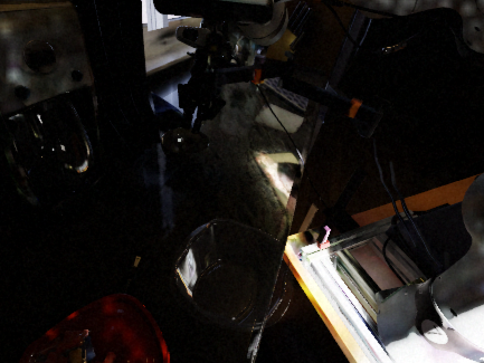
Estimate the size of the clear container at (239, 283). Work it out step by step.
Real span ≈ 17.4 cm
Opposite edges: (175, 255), (291, 296)
Span in pixels = √((291 − 175)² + (296 − 255)²) = 123 px
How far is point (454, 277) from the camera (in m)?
0.352
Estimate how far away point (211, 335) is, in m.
0.367
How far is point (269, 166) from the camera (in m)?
0.702
